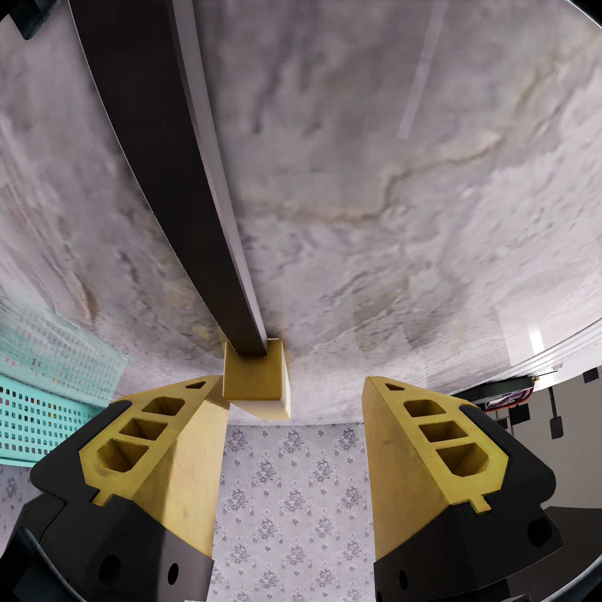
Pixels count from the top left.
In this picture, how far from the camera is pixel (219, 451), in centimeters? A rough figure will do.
8 cm.

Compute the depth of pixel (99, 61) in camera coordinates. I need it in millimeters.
10 mm.

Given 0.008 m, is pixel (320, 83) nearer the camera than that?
No.

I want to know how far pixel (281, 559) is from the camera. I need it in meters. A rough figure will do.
0.41 m.

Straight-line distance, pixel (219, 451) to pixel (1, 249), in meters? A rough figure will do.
0.08 m.

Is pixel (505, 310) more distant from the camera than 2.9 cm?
Yes.

